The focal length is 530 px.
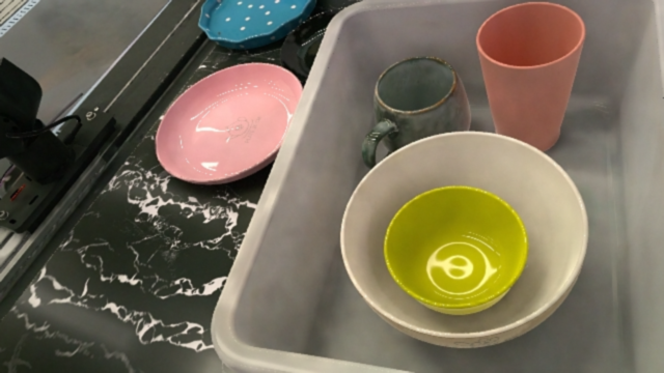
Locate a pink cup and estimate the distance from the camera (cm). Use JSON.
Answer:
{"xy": [546, 33], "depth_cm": 49.0}

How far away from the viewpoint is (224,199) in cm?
61.7

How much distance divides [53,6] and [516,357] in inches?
42.14

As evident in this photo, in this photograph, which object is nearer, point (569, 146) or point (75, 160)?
point (569, 146)

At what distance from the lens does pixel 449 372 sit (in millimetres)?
430

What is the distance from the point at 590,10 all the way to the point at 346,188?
28.3cm

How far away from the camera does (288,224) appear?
441 millimetres

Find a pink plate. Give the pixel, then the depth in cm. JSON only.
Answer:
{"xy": [259, 113], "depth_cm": 68.4}

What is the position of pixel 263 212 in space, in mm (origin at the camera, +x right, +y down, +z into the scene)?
(-55, 21, 420)

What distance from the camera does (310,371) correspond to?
13.03 inches

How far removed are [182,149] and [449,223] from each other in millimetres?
373

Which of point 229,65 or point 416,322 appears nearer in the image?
point 416,322

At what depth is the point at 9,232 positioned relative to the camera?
68.6 centimetres

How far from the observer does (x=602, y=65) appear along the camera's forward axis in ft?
1.715

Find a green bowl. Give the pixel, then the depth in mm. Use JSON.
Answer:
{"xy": [459, 250], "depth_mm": 469}

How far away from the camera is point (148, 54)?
0.845 metres

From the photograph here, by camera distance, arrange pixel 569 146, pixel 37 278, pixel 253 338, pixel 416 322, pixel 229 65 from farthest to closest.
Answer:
pixel 229 65 → pixel 37 278 → pixel 569 146 → pixel 416 322 → pixel 253 338

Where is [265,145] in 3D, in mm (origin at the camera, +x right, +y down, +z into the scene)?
(-82, -50, 647)

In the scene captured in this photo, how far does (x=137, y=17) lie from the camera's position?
3.078 feet

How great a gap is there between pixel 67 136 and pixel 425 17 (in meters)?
0.500
